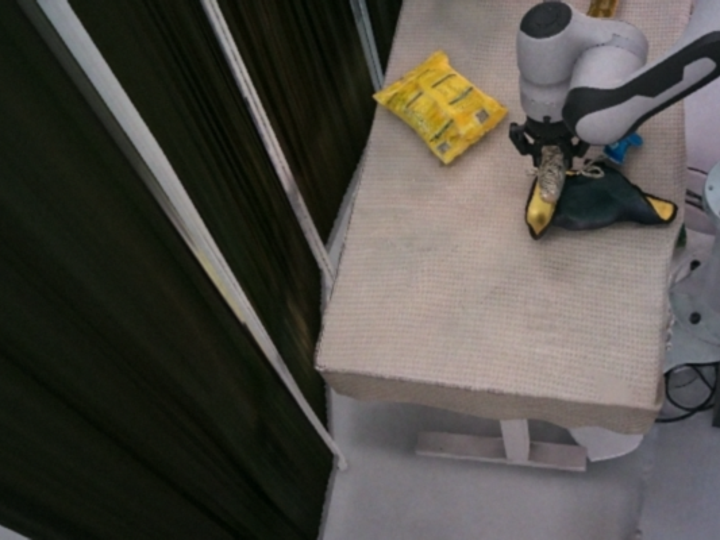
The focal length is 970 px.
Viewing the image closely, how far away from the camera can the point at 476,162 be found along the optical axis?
186.6 cm

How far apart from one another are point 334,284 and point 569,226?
17.33 inches

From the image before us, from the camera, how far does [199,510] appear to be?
1541 mm

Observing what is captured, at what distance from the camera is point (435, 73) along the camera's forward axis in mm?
1914

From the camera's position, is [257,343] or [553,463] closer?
[257,343]

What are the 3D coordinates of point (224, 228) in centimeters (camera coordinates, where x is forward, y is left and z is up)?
(160.4, 22.3, 6.8)

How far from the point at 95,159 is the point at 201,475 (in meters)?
0.603

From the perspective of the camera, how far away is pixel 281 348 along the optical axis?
1932 mm

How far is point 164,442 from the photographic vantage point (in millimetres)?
1393

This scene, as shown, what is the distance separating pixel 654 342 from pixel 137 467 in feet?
2.851

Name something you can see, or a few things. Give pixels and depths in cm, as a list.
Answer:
- yellow snack bag (442, 91): 188.9 cm

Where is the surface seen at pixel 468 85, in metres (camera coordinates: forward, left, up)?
(1.890, -0.211, 0.360)

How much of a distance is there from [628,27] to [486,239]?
560 millimetres

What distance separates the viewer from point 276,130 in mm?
2142

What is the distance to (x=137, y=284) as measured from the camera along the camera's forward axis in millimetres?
1268

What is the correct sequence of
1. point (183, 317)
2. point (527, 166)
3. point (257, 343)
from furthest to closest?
1. point (527, 166)
2. point (257, 343)
3. point (183, 317)

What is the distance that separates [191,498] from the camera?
150.6 centimetres

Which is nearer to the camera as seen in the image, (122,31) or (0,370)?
(0,370)
